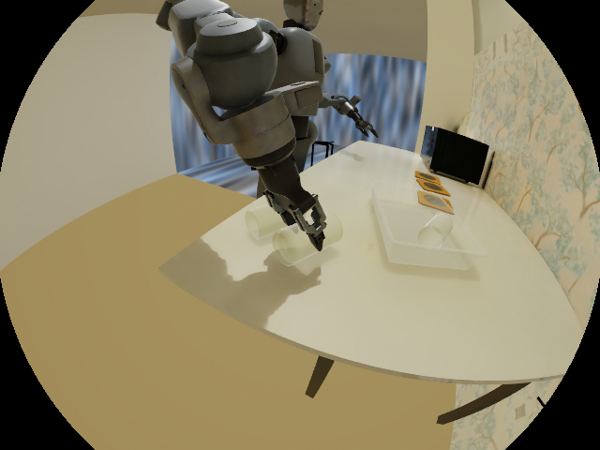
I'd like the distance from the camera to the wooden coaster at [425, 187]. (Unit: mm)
798 millimetres.
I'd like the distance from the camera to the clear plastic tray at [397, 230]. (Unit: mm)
486 millimetres.
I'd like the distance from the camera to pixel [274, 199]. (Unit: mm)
313 millimetres.
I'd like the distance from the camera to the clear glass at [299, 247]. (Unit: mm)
323 millimetres.
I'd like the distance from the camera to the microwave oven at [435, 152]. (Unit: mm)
1016 millimetres.
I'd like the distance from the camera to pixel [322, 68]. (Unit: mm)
676 millimetres.
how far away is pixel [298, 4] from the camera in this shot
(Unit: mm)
487 millimetres.
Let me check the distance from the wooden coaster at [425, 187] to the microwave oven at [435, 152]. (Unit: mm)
428 millimetres.
